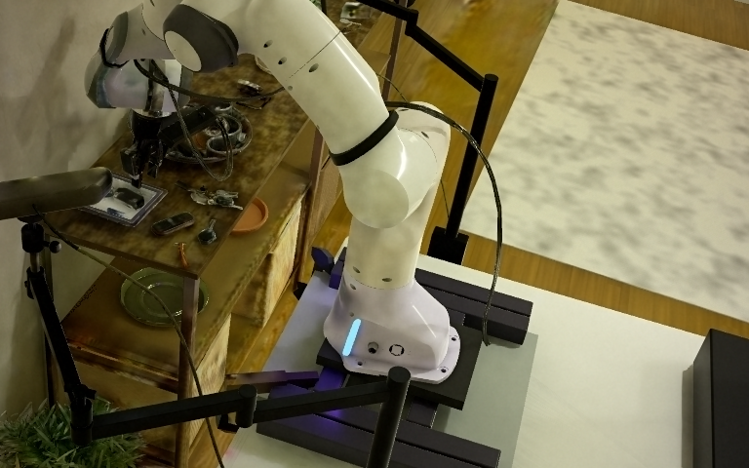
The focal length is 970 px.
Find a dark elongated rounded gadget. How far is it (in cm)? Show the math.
Location: (173, 221)
Opposite edges: (153, 232), (193, 216)
Span in pixels = sqrt((193 - 153)^2 + (232 - 216)^2) = 43 px
True span ≈ 9.1 cm
Depth = focal length * true span / span in pixels = 970 * 9.1 / 43 = 205.3 cm
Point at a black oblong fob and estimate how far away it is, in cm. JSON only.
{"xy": [137, 201], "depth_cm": 198.6}
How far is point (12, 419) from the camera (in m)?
2.086
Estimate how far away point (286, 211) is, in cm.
263.3
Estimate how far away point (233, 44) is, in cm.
133.7
